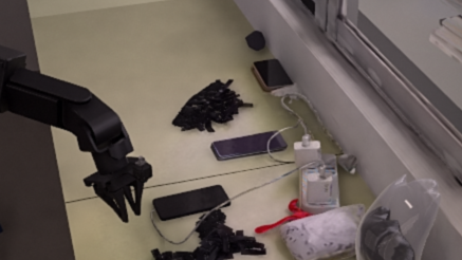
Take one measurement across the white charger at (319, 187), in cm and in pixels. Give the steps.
Physical size ~ 7.4 cm
Opposite edges: (319, 166), (319, 202)
Size in the image = 202 - 166 = 36 px
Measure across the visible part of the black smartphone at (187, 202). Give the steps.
Physical size ~ 15.0 cm
Opposite edges: (156, 210), (227, 194)
Size in the image = sqrt((227 - 156)**2 + (210 - 194)**2) = 73 px
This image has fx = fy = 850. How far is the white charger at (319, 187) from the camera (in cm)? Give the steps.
Distance = focal length * physical size / size in the image = 850 * 7.4 / 36 = 174.7 cm
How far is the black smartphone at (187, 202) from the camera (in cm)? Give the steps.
Distance = focal length * physical size / size in the image = 850 * 15.0 / 73 = 174.7 cm
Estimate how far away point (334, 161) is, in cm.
179.3
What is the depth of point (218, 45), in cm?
234.6
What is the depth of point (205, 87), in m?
2.148
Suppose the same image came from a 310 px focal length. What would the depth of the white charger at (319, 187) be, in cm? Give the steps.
Distance = focal length * physical size / size in the image = 310 * 7.4 / 36 = 63.7 cm
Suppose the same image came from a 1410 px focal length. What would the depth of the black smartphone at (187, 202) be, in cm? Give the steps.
Distance = focal length * physical size / size in the image = 1410 * 15.0 / 73 = 289.7 cm
